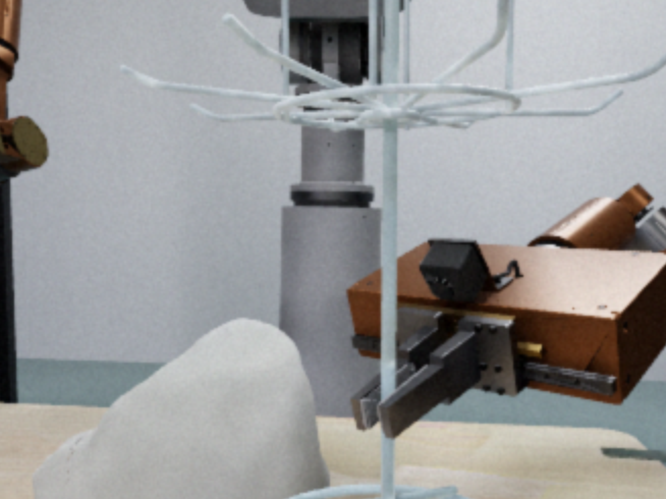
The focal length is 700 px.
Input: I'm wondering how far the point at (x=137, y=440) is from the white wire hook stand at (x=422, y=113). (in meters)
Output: About 0.241 m.
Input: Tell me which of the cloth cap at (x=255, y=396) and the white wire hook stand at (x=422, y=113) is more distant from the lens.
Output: The cloth cap.
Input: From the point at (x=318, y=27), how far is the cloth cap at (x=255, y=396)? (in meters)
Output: About 0.793 m.
